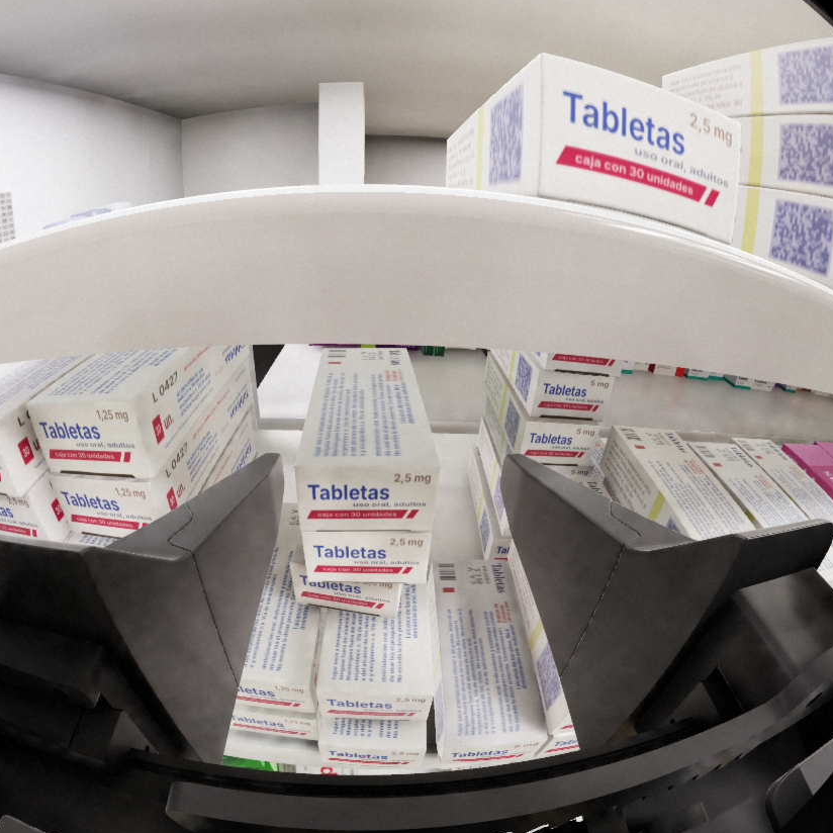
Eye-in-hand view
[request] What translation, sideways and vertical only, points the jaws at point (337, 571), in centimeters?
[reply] 2 cm left, then 5 cm down
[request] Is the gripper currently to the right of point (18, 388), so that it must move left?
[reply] Yes
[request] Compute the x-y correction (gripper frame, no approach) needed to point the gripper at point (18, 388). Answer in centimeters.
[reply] 13 cm left, then 2 cm up
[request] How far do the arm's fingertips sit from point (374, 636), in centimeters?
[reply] Around 8 cm
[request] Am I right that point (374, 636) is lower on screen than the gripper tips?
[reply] Yes
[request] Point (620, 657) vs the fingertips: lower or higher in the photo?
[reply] Lower
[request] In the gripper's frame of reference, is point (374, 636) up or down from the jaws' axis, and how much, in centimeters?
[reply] 8 cm down
